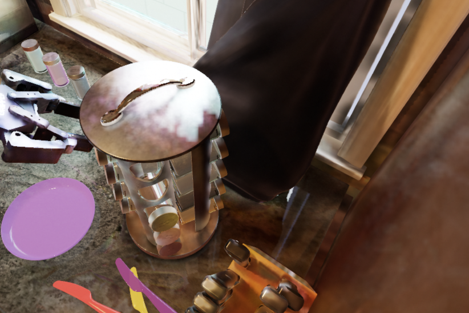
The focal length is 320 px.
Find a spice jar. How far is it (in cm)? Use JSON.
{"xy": [166, 221], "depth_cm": 47.6}
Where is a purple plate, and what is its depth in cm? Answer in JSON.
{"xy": [63, 211], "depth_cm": 68.2}
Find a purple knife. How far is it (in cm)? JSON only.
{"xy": [166, 312], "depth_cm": 55.9}
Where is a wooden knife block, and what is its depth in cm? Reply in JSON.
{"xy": [271, 296], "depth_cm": 28.7}
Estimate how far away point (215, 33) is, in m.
0.61
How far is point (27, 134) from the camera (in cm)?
38.3
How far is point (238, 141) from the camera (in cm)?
63.5
